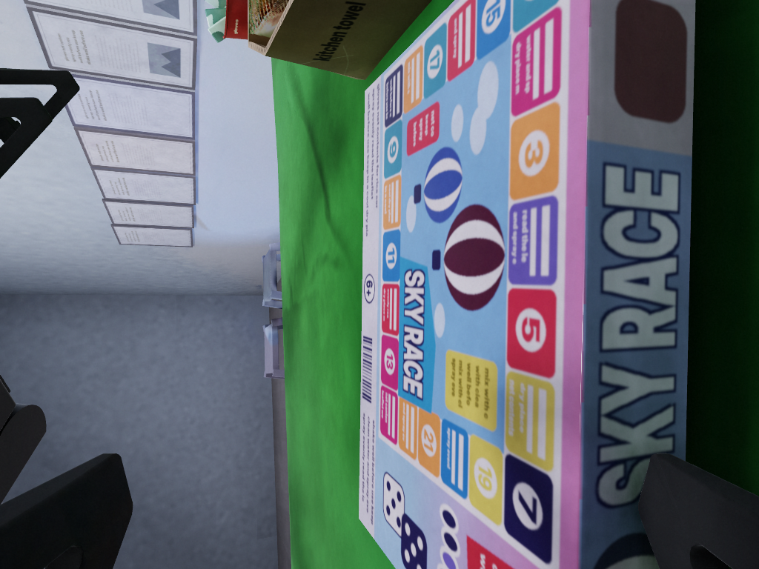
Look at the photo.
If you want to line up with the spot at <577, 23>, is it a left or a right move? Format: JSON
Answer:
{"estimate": "right"}
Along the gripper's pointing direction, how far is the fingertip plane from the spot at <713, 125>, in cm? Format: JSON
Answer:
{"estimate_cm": 5.1}
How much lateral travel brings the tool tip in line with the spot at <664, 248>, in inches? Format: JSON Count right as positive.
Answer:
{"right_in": 2.2}
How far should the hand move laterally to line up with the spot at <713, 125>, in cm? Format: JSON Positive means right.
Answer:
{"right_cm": 7.8}
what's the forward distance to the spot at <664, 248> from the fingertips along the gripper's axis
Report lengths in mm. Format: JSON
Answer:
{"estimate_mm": 23}
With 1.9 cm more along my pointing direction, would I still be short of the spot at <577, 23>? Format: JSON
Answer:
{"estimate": true}
